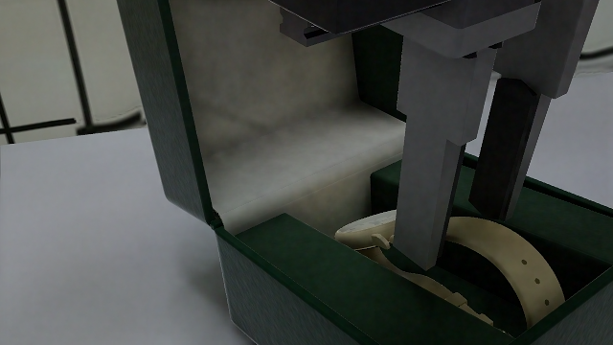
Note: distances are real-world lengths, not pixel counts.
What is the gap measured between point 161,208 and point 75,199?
5.2 cm

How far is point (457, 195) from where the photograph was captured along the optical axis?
0.237 m

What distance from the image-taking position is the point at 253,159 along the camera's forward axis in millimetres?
254

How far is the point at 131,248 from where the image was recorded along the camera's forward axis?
29.5 centimetres

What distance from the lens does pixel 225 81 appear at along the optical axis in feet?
0.833

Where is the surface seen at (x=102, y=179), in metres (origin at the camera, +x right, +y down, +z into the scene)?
(-0.113, 0.004, 0.362)

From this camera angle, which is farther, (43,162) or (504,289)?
(43,162)

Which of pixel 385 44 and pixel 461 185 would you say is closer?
pixel 461 185

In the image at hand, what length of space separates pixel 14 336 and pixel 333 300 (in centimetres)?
13.3

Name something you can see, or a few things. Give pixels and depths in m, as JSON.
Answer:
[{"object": "cream watch", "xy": [533, 297], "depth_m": 0.176}]

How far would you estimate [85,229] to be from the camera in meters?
0.314

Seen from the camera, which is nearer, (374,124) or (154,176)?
(374,124)

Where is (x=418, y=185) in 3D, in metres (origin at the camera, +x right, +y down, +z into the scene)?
(0.030, 0.003, 0.175)

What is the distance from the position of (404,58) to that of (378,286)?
0.069m

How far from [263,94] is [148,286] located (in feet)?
0.299

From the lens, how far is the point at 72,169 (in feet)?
1.240

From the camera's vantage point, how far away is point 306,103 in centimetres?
28.0

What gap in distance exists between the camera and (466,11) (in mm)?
117
